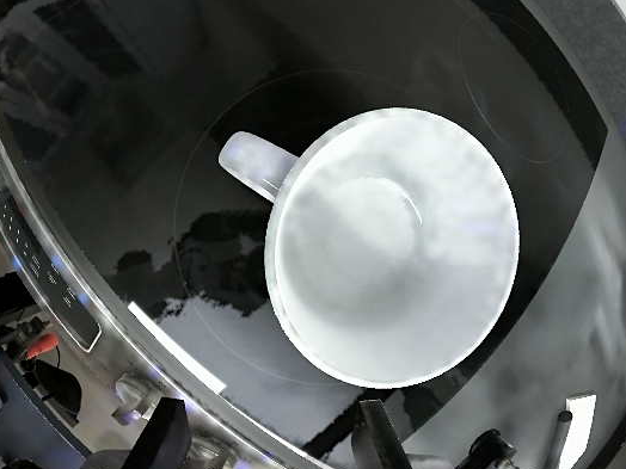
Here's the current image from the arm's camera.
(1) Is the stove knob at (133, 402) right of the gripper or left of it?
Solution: Left, judging by the image.
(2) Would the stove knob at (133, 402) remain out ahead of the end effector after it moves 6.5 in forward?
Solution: no
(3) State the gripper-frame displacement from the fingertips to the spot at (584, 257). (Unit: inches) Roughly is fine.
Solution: Should be 14 in right, 0 in up and 5 in forward.
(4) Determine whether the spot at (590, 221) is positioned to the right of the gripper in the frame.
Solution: yes
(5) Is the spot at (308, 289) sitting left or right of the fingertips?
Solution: Looks like right.
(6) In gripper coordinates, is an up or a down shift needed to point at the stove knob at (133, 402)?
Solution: For pointing at the stove knob at (133, 402), the required vertical shift in the gripper's frame is down.
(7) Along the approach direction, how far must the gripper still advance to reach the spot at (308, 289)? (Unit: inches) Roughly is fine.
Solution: Roughly 4 in.
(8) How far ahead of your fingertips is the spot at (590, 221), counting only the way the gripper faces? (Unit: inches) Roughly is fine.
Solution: Approx. 5 in.
